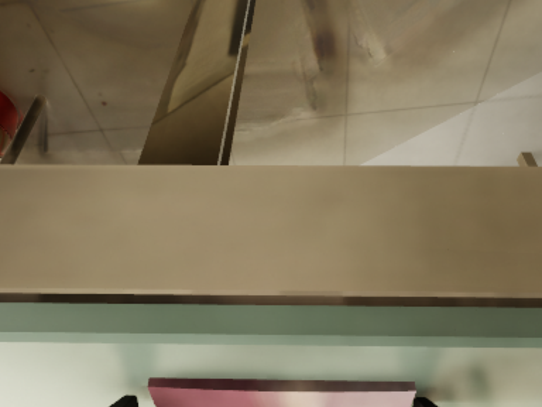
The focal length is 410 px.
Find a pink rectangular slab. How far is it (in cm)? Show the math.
Pixel: (223, 394)
Endpoints: (152, 399), (411, 403)
Apparent size = sqrt((411 - 152)^2 + (403 - 399)^2) = 259 px
Actual size: about 6.4 cm
Depth = focal length * actual size / apparent size = 410 * 6.4 / 259 = 10.1 cm
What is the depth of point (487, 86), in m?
0.92
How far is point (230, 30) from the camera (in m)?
0.27
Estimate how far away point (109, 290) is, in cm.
8.9
